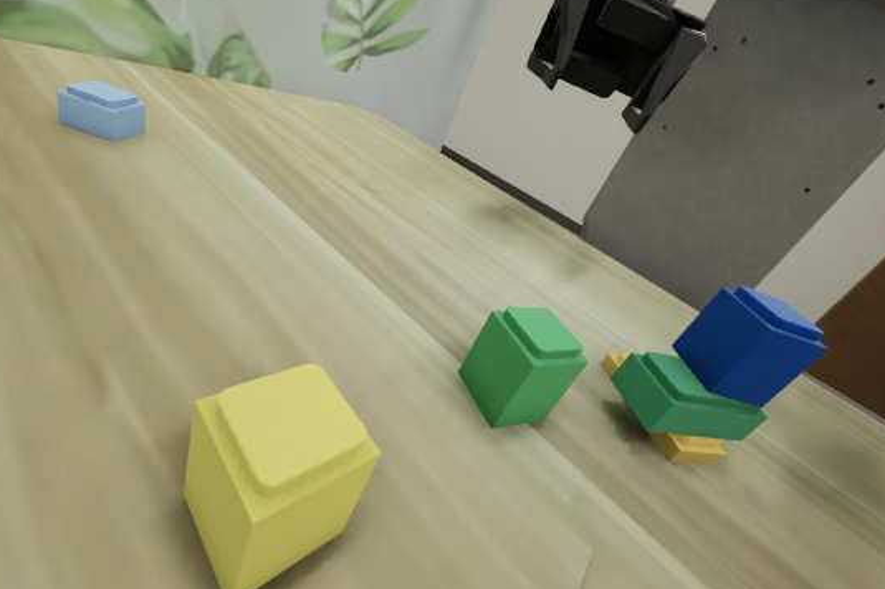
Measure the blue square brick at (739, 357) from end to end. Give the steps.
Actual span ≈ 5.3 cm
Endpoints: (709, 392), (786, 304)
Span in pixels = √((786 - 709)² + (392 - 304)²) = 117 px
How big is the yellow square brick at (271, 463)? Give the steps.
Actual span ≈ 5.0 cm
Endpoints: (193, 516), (352, 410)
Span in pixels = √((352 - 193)² + (516 - 410)²) = 191 px
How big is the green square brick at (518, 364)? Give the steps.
Actual span ≈ 5.3 cm
Endpoints: (481, 413), (556, 316)
Span in pixels = √((556 - 481)² + (413 - 316)²) = 123 px
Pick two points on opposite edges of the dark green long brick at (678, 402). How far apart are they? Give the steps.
Actual span ≈ 7.1 cm
Endpoints: (619, 367), (741, 441)
Span in pixels = √((741 - 619)² + (441 - 367)²) = 143 px
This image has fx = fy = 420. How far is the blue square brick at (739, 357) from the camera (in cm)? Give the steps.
Distance from the camera = focal length · actual span / span in pixels = 420 · 5.3 / 117 = 19.0 cm
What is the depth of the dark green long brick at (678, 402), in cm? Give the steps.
Distance from the camera = focal length · actual span / span in pixels = 420 · 7.1 / 143 = 20.9 cm
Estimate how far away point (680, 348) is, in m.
0.21
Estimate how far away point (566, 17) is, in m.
0.27
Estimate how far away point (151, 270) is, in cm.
17.8
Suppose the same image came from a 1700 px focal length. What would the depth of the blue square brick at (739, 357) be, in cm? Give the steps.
Distance from the camera = focal length · actual span / span in pixels = 1700 · 5.3 / 117 = 77.0 cm
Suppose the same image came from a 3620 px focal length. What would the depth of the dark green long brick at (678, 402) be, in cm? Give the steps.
Distance from the camera = focal length · actual span / span in pixels = 3620 · 7.1 / 143 = 179.7 cm
